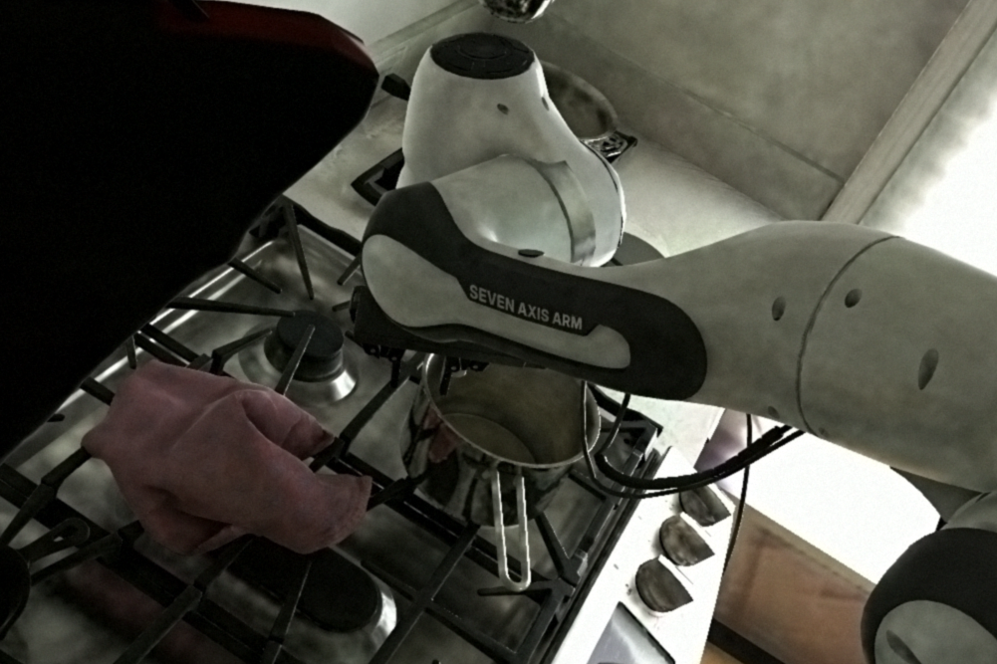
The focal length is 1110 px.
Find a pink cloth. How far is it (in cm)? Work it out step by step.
Pixel: (250, 444)
Edges: (114, 394), (329, 546)
Apparent span = √((329 − 114)² + (546 − 394)²) = 263 px
True span ≈ 22.7 cm
Distance = focal length × true span / apparent span = 1110 × 22.7 / 263 = 95.8 cm
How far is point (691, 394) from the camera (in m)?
0.578
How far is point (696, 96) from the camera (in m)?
1.793
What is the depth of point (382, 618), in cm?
98.5
